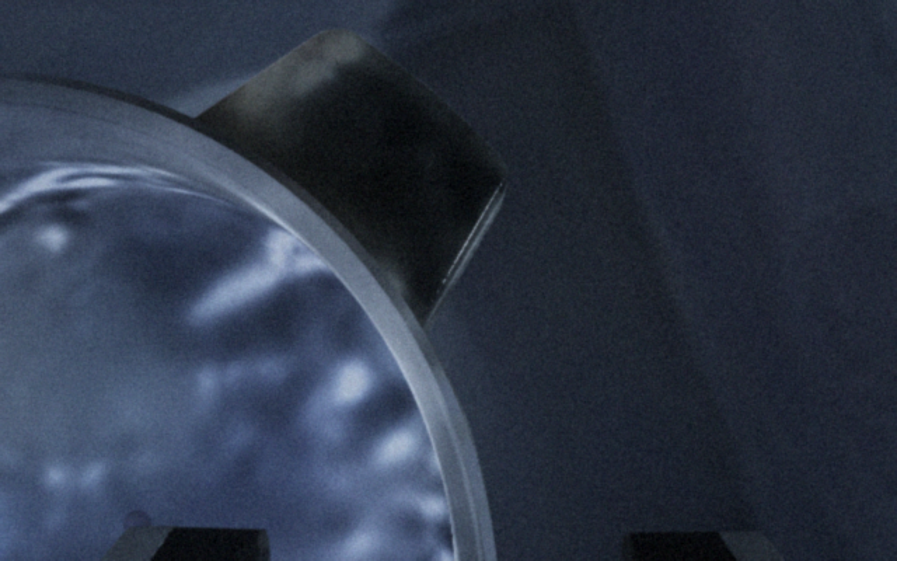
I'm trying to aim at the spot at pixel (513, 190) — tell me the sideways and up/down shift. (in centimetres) right 1 / up 4
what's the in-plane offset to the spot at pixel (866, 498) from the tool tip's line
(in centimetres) right 5 / up 0
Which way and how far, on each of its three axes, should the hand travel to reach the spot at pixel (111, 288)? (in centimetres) left 6 / up 2 / forward 6
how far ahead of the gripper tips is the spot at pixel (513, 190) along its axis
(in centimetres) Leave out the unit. 7
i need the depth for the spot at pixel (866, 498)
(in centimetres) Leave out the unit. 11
